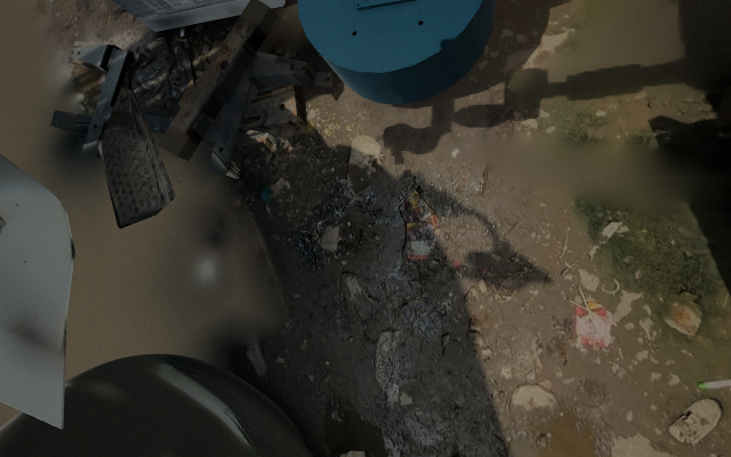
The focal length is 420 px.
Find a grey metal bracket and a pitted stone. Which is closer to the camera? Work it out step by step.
Grey metal bracket: at (290, 73), depth ≈ 145.9 cm
Pitted stone: at (700, 422), depth ≈ 103.5 cm
Comparison: 103.5 < 145.9
Closer to the camera: pitted stone
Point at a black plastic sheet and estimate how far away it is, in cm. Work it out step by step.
Location: (162, 86)
Edge pixels: (146, 111), (169, 34)
Apparent size = sqrt((169 - 146)^2 + (111 - 34)^2) = 80 px
Real size ≈ 33.3 cm
Distance = focal length * real size / apparent size = 420 * 33.3 / 80 = 174.8 cm
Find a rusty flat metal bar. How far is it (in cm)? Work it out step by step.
Location: (237, 50)
Edge pixels: (172, 154), (267, 4)
Apparent size = sqrt((267 - 172)^2 + (154 - 4)^2) = 178 px
Real size ≈ 63.2 cm
Distance = focal length * real size / apparent size = 420 * 63.2 / 178 = 149.1 cm
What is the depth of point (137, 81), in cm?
174.0
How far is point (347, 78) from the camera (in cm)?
124.8
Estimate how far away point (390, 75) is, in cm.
114.5
